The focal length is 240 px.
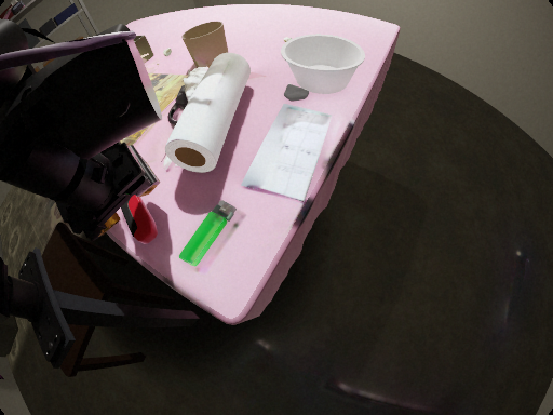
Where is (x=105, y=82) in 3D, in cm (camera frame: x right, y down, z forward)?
(-9.2, -6.7, 9.0)

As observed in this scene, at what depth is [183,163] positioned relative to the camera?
282mm

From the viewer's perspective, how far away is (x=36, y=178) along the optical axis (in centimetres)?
9.2

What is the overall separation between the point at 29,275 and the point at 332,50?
672 millimetres

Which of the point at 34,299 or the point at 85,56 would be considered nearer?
the point at 85,56

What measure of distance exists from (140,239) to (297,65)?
1.006 feet

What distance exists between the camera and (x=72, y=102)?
86 mm

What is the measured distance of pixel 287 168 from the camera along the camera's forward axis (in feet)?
0.927

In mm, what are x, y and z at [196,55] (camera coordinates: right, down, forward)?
(-154, -290, 367)

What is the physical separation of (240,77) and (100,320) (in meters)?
0.529

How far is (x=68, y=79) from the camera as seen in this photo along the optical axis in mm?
75

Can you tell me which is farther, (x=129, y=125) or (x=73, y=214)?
(x=73, y=214)

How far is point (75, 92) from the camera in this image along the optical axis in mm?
83

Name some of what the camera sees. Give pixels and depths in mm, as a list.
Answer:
- green lighter (228, 211): 257 mm
- flat dark grey polygon (290, 92): 336 mm
- white tub (332, 53): 349 mm
- red utility knife (147, 232): 250 mm
- printed paper sheet (293, 138): 302 mm
- white paper towel roll (200, 126): 247 mm

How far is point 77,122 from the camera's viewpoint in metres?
0.091

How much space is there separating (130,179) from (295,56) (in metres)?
0.327

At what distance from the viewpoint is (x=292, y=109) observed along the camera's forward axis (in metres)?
0.327

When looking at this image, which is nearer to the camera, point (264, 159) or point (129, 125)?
point (129, 125)
